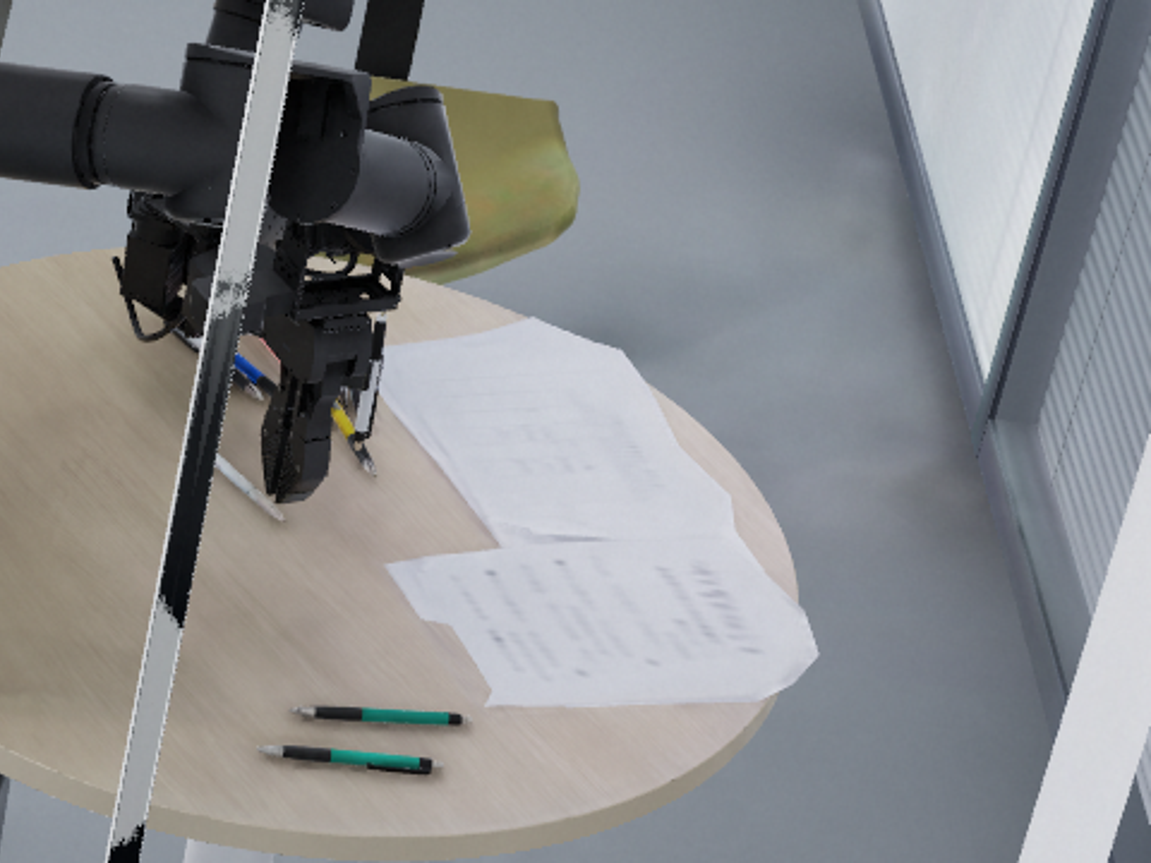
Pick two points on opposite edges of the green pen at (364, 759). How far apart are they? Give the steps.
True span ≈ 14.7 cm
Edges: (257, 749), (443, 768)
Apparent span = √((443 − 257)² + (768 − 749)²) = 187 px
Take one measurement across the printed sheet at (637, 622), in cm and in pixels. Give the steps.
True span ≈ 30.7 cm
Edges: (453, 626), (807, 620)
Apparent span = √((807 − 453)² + (626 − 620)²) = 354 px
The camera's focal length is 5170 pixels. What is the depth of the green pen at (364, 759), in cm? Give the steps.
Depth = focal length × true span / apparent span = 5170 × 14.7 / 187 = 406.4 cm
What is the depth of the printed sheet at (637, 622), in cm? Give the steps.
Depth = focal length × true span / apparent span = 5170 × 30.7 / 354 = 448.4 cm
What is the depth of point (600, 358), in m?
4.606
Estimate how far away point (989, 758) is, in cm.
552.6
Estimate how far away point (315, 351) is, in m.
4.085
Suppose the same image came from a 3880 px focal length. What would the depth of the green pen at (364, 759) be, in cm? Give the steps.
Depth = focal length × true span / apparent span = 3880 × 14.7 / 187 = 305.0 cm
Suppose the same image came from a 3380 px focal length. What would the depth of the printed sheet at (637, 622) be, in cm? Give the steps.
Depth = focal length × true span / apparent span = 3380 × 30.7 / 354 = 293.1 cm
